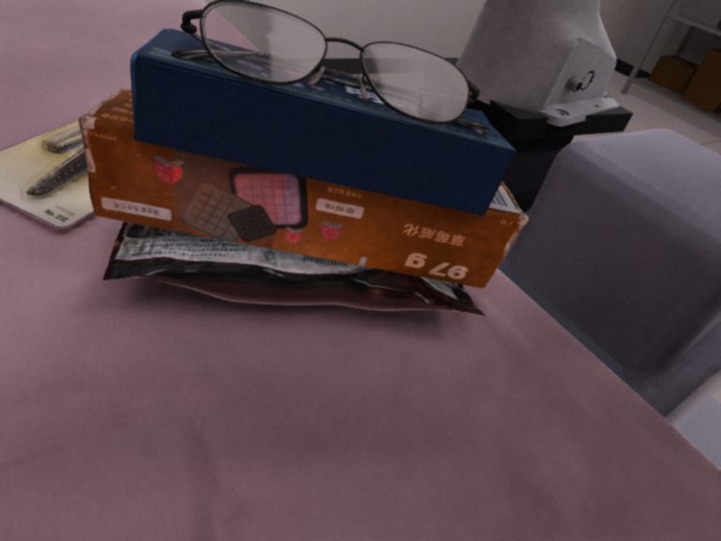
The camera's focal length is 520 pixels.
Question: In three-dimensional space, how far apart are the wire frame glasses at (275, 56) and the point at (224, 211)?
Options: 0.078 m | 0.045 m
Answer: 0.078 m

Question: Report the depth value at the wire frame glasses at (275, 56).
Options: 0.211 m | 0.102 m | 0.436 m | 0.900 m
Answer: 0.211 m

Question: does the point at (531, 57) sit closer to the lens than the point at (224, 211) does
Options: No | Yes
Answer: No

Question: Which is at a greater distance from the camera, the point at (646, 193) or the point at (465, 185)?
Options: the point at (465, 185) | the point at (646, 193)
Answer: the point at (646, 193)

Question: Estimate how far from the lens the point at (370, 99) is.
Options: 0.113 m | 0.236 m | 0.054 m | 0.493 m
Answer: 0.236 m

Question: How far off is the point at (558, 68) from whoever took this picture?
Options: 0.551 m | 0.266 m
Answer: 0.551 m

